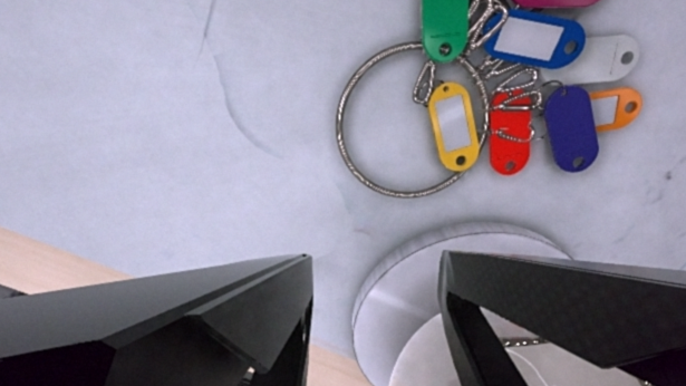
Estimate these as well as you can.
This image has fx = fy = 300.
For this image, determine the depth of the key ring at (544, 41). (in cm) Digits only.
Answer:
15.3
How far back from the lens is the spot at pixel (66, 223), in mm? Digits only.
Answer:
196
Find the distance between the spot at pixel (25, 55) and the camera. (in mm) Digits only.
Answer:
161
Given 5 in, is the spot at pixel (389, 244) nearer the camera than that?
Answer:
No
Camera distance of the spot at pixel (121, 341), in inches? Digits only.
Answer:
0.5
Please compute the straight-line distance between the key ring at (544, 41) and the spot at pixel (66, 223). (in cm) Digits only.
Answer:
29.9
